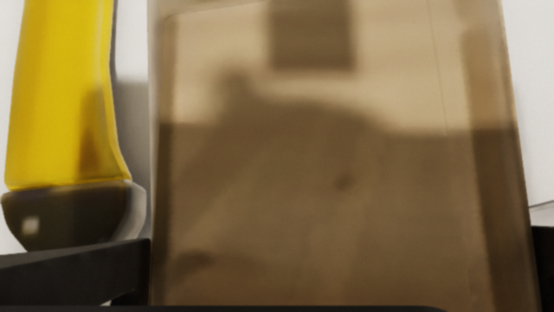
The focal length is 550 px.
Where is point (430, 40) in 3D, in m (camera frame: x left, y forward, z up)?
(-0.035, 0.127, 0.026)

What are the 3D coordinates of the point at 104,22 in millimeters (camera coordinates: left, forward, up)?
(61, 196, 47)

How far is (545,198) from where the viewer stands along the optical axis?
17.3 cm

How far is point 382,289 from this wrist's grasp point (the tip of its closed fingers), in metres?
0.02

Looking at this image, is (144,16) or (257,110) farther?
(144,16)

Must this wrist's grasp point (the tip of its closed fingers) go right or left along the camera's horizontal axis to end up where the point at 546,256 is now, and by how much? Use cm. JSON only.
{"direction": "right", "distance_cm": 4.3}

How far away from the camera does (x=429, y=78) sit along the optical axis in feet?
0.41

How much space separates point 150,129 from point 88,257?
5.4 cm

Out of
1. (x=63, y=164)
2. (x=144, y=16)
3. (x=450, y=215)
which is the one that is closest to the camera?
(x=450, y=215)

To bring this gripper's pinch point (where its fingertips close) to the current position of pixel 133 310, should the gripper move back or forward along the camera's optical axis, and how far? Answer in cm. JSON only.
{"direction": "back", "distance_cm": 8.1}

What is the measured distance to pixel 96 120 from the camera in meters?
0.18

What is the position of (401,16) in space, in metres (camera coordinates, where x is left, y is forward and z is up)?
(-0.029, 0.130, 0.033)

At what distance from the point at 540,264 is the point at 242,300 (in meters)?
0.06

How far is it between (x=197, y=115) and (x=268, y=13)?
3.1 cm

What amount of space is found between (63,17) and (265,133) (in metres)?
0.11

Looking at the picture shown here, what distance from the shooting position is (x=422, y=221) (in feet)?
0.38

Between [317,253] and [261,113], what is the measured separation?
3.4cm

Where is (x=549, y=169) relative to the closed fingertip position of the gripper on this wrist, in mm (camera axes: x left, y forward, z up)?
(-72, 44, 20)

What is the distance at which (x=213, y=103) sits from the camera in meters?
0.13

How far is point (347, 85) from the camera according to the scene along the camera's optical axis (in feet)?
0.42

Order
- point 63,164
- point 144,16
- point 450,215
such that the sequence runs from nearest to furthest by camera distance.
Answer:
point 450,215, point 63,164, point 144,16

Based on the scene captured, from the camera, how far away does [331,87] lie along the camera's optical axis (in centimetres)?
12.7

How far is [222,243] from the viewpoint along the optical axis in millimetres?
120

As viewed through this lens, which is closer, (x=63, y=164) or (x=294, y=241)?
(x=294, y=241)

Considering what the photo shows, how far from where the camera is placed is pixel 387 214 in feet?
0.38

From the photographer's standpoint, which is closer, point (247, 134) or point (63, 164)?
point (247, 134)
